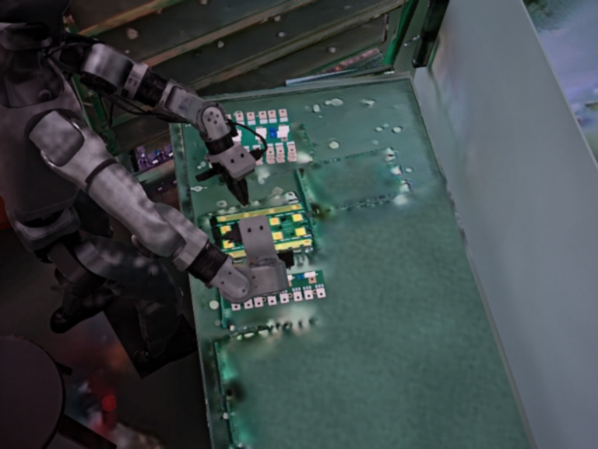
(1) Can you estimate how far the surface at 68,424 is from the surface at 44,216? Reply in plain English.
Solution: Straight-line distance, the surface at 44,216 to the surface at 68,424: 21.1 in.
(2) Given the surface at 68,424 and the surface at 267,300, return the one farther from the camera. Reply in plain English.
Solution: When the surface at 68,424 and the surface at 267,300 are compared by camera distance, the farther is the surface at 68,424.
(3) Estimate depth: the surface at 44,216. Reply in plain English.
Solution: From the viewpoint of this photo, the surface at 44,216 is 50.8 in away.
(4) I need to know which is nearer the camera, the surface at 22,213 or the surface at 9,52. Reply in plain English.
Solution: In the depth comparison of the surface at 22,213 and the surface at 9,52, the closer one is the surface at 9,52.
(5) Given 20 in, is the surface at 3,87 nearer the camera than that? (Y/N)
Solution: N
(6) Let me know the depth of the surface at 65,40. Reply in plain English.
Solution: Along the camera's viewing axis, the surface at 65,40 is 43.7 in out.
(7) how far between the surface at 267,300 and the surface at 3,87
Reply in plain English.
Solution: In the real scene, the surface at 267,300 and the surface at 3,87 are separated by 21.5 in, point to point.
